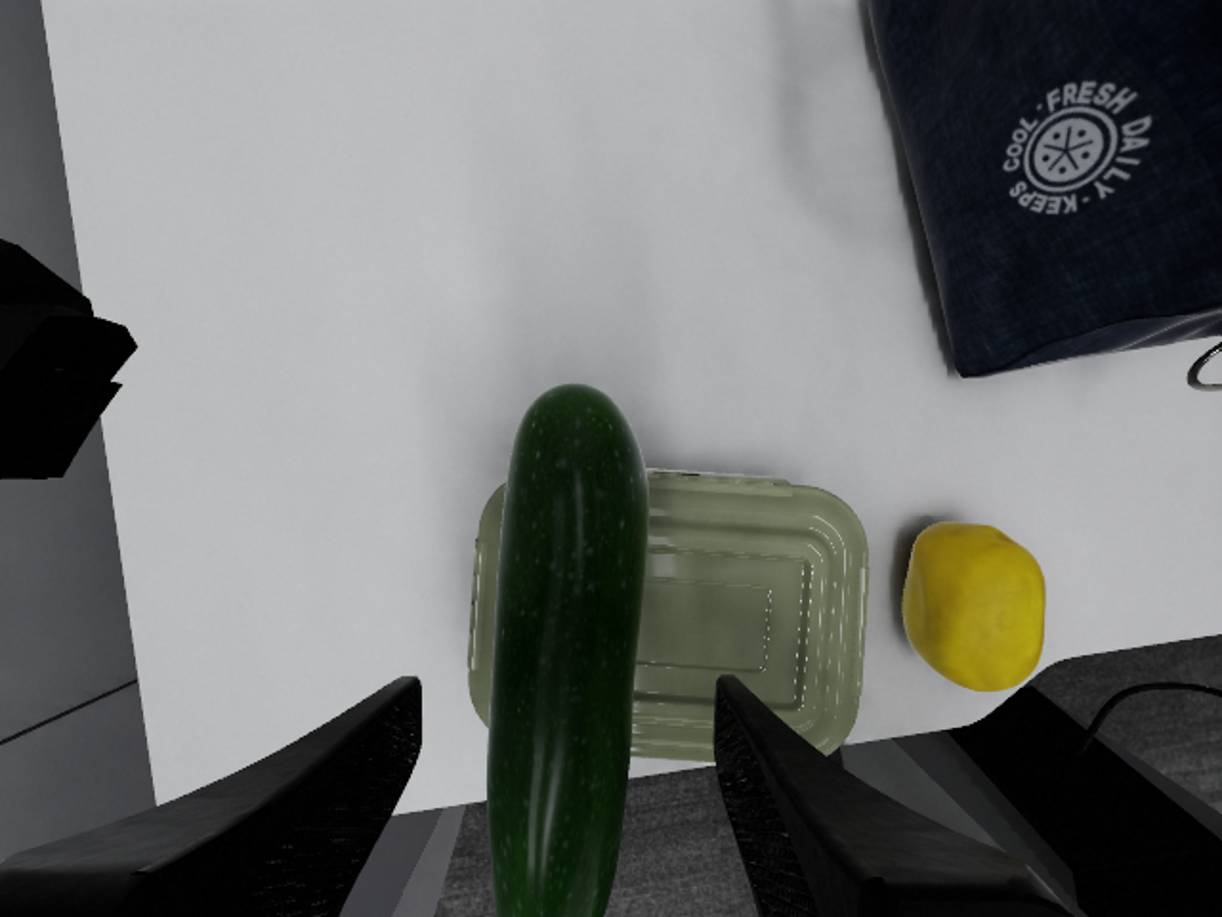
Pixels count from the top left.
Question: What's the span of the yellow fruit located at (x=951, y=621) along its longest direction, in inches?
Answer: 2.7

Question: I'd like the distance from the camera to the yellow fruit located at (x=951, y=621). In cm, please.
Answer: 17.6

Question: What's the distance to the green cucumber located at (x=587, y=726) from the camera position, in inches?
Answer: 4.6

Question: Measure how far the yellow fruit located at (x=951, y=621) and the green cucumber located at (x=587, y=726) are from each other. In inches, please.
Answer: 6.1

